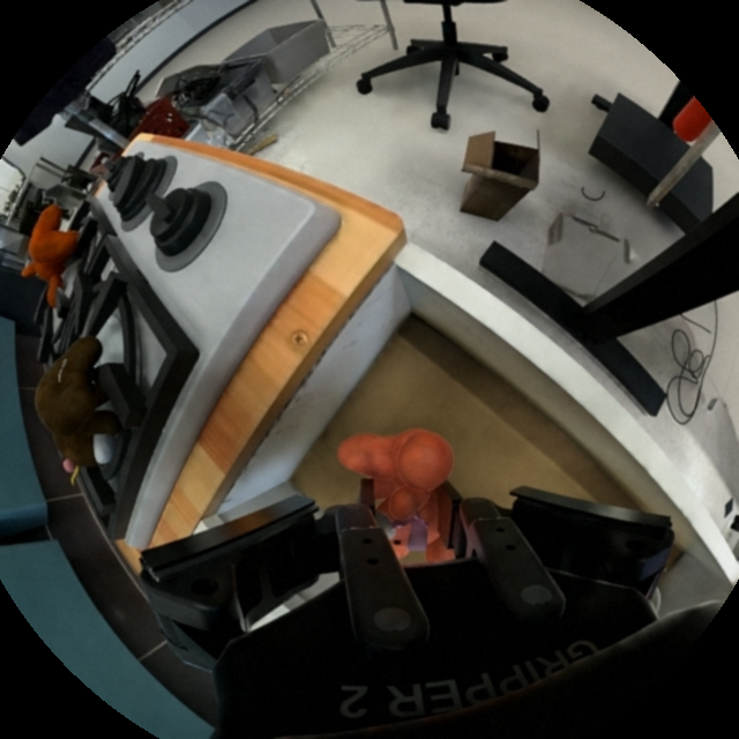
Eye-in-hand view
| estimated depth of the stove knob near column 170, row 214 | 0.091 m |
| the point at column 441, row 499 range from camera | 0.112 m |
| the carton near column 495, row 186 depth from viewpoint | 0.512 m |
| viewer distance to the orange brown plush toy near column 60, row 249 | 0.109 m |
